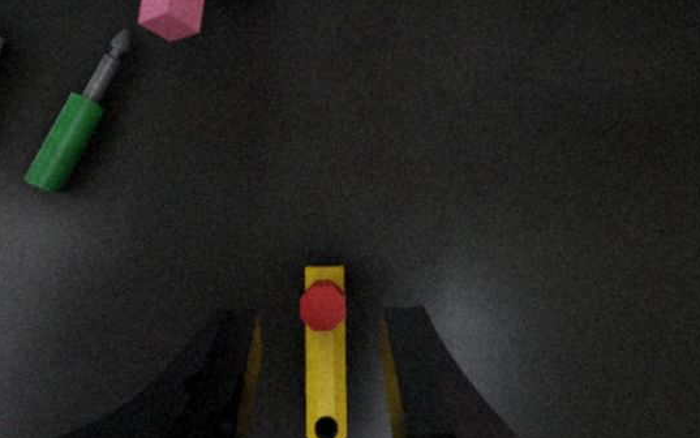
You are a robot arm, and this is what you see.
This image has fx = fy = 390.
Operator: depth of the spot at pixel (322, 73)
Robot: 19.2 cm, roughly.
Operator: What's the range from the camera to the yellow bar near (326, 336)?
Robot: Estimated at 16.4 cm.
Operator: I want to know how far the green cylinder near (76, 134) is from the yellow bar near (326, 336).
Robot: It comes to 14.5 cm.
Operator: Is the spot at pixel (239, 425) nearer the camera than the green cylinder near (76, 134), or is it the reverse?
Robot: The nearer one is the spot at pixel (239, 425).
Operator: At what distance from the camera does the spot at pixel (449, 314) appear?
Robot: Maybe 18.5 cm.
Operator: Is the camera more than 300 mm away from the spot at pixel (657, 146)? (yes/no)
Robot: no
